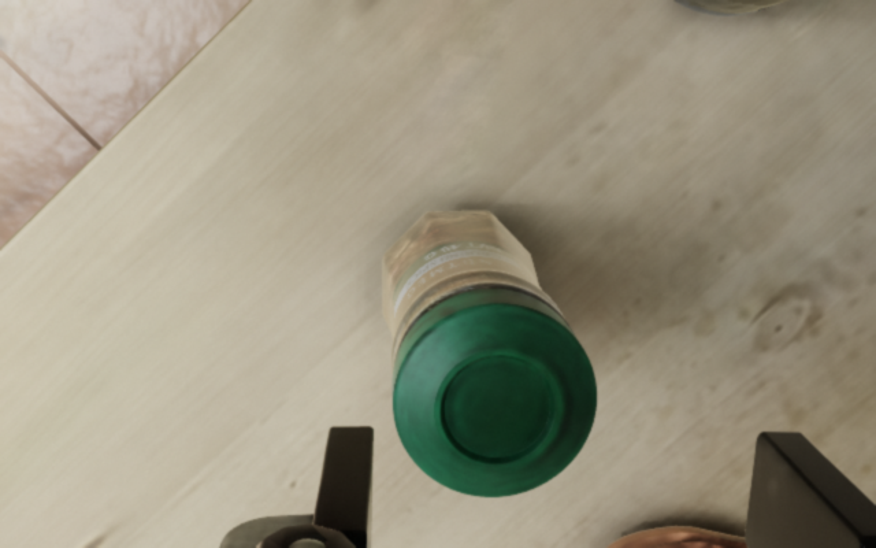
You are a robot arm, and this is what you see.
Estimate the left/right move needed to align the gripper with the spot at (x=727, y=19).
7 centimeters right
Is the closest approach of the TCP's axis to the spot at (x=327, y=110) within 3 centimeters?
No
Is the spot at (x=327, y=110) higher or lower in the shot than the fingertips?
Higher
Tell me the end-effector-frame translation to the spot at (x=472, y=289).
1 centimeter left, 2 centimeters up, 4 centimeters forward
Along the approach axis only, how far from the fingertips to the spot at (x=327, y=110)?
14 centimeters
